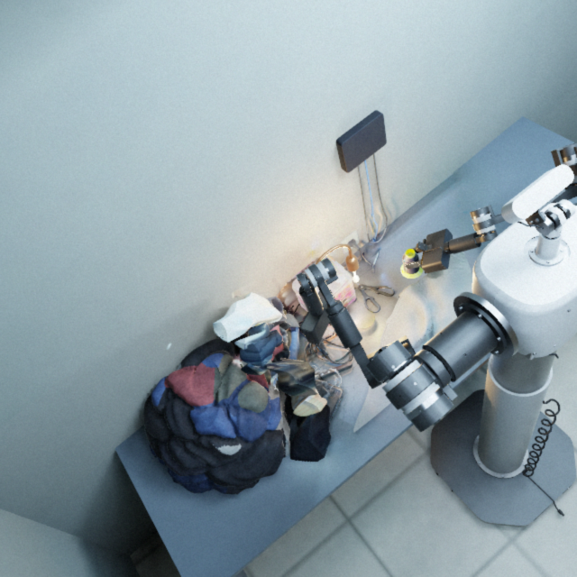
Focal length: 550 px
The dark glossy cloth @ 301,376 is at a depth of 168 centimeters.
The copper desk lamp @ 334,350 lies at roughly 193 centimeters from the camera.
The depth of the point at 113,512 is 216 centimeters.
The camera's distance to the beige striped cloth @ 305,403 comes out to 170 centimeters.
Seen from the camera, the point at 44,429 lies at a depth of 166 centimeters.
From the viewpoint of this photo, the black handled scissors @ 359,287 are 205 centimeters away.
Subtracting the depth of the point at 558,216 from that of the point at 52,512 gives 84 centimeters.
